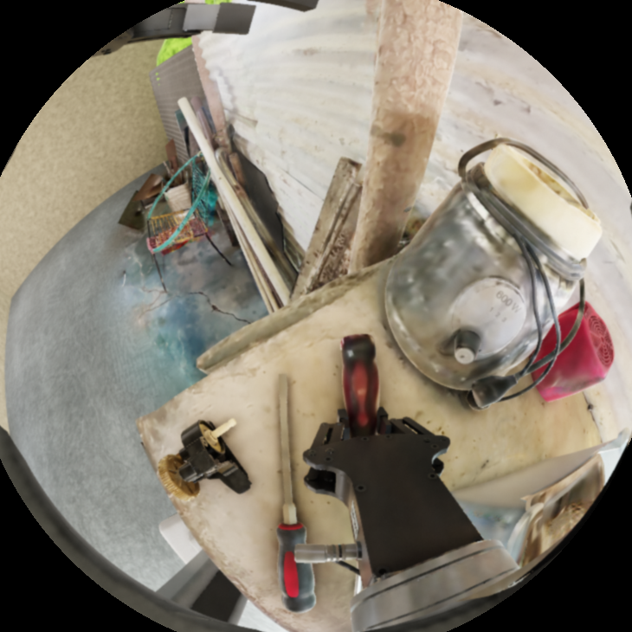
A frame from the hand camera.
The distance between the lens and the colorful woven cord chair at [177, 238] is 119.6 cm.
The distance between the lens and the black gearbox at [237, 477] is 16.4 cm.
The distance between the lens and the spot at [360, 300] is 25.6 cm.
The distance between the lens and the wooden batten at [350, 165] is 41.1 cm.
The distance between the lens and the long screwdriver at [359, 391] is 17.7 cm.
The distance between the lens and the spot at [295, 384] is 21.3 cm.
